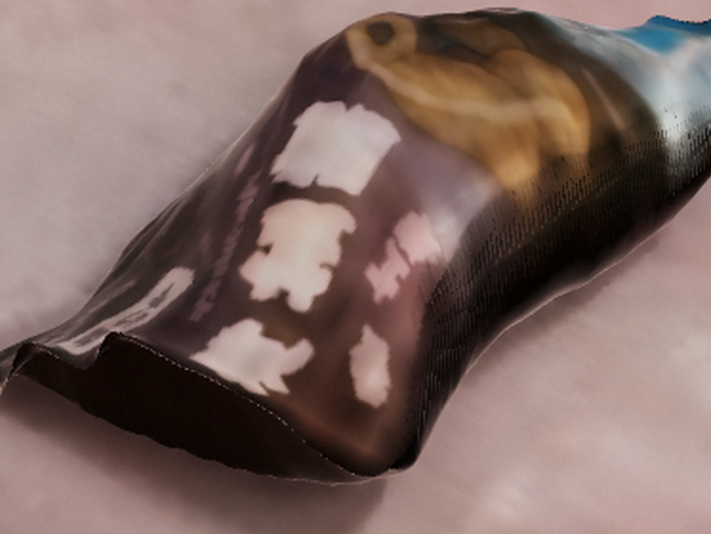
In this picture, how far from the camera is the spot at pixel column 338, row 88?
451 mm
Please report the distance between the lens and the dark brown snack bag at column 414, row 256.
433 mm
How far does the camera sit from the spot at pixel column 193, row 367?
425 mm
